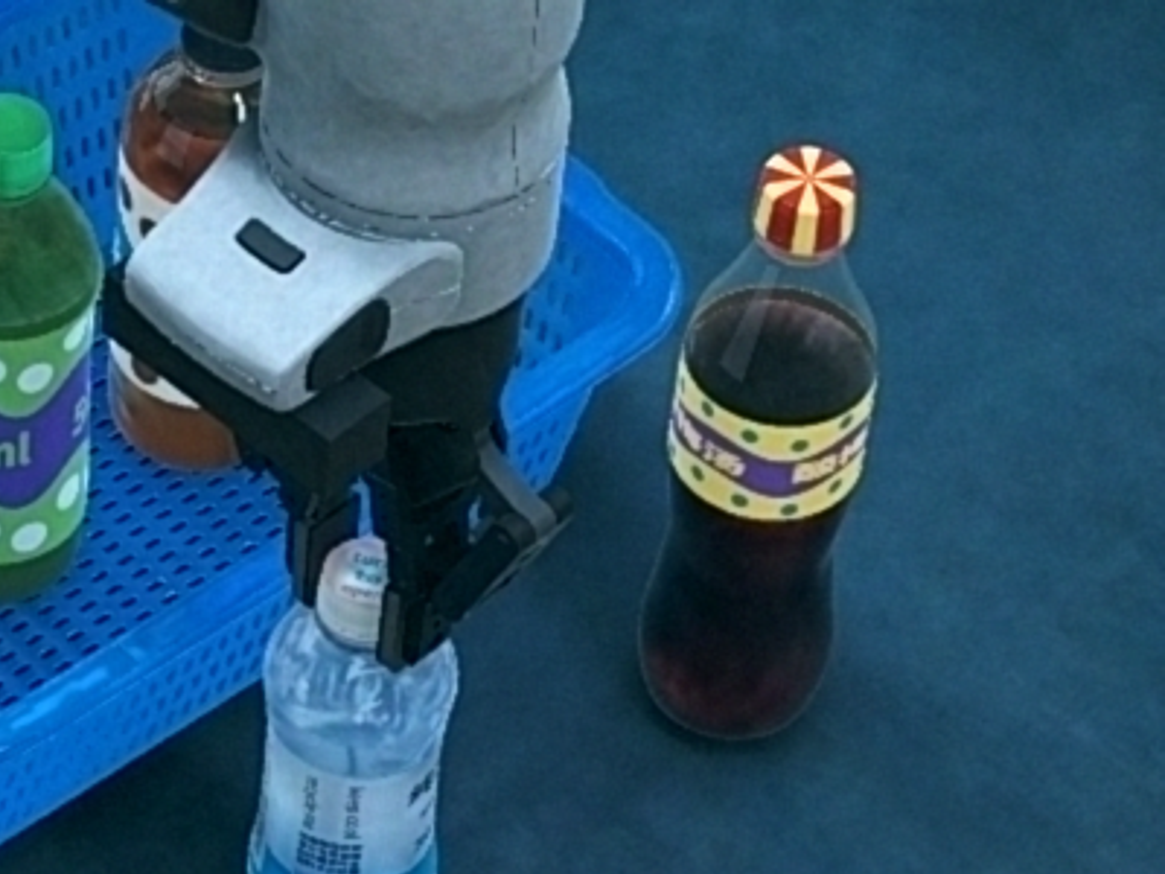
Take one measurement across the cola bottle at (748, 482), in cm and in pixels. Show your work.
Real size ≈ 6.0 cm
Edge pixels: (667, 470), (849, 499)
Size in the image = √((849 − 667)² + (499 − 470)²) = 184 px
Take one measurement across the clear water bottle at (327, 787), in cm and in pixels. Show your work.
Real size ≈ 5.4 cm
Edge pixels: (262, 780), (433, 799)
Size in the image = √((433 − 262)² + (799 − 780)²) = 172 px
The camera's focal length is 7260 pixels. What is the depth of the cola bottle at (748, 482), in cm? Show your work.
Depth = focal length × real size / size in the image = 7260 × 6.0 / 184 = 236.7 cm
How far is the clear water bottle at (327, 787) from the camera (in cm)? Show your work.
Depth = focal length × real size / size in the image = 7260 × 5.4 / 172 = 227.9 cm
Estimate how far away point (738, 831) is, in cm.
241.1
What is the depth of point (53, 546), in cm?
242.9
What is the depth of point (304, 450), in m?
2.056
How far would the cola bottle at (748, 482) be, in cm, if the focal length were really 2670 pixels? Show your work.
Depth = focal length × real size / size in the image = 2670 × 6.0 / 184 = 87.1 cm
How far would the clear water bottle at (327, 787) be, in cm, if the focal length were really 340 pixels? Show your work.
Depth = focal length × real size / size in the image = 340 × 5.4 / 172 = 10.7 cm
